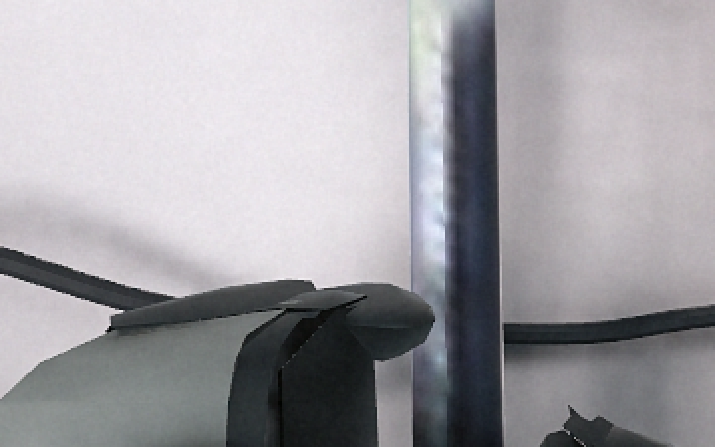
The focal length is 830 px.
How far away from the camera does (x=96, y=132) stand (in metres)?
0.155

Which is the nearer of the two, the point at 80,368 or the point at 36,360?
the point at 80,368

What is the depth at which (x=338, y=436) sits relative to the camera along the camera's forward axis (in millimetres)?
69

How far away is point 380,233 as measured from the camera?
5.80 inches

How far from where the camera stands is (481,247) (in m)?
0.093

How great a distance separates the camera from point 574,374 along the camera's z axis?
0.460 feet

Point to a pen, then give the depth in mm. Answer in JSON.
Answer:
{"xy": [453, 70], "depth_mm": 95}

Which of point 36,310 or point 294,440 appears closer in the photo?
point 294,440

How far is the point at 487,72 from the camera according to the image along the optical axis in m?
0.096

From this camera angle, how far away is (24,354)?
5.90 inches

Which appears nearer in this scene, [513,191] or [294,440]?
[294,440]

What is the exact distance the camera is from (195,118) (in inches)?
6.06

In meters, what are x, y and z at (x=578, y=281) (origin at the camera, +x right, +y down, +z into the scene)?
(0.039, 0.010, 0.143)

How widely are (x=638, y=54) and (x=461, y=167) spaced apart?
7.2 centimetres

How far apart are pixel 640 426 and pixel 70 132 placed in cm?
11.4

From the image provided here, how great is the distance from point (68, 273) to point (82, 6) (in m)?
0.060

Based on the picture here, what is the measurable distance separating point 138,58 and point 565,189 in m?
0.081

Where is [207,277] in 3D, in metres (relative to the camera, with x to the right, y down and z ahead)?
(-0.026, 0.010, 0.149)
